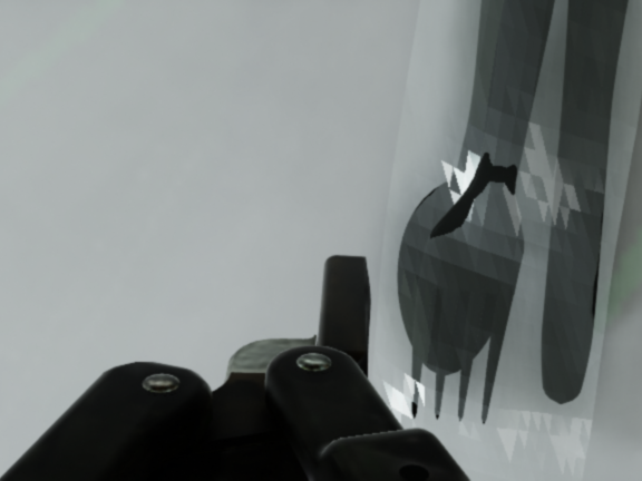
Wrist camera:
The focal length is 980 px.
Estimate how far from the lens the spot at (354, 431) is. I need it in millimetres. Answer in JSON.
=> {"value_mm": 107}
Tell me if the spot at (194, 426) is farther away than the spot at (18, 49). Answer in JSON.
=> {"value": false}
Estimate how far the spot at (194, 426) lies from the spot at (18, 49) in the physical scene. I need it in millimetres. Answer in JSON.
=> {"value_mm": 141}
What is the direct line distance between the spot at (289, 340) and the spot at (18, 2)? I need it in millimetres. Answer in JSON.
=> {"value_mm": 124}
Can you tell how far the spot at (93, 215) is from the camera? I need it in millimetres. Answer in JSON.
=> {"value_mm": 240}
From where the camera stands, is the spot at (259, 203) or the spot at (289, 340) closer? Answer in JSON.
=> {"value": "spot at (289, 340)"}
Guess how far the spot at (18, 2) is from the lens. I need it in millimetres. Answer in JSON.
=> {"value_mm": 221}
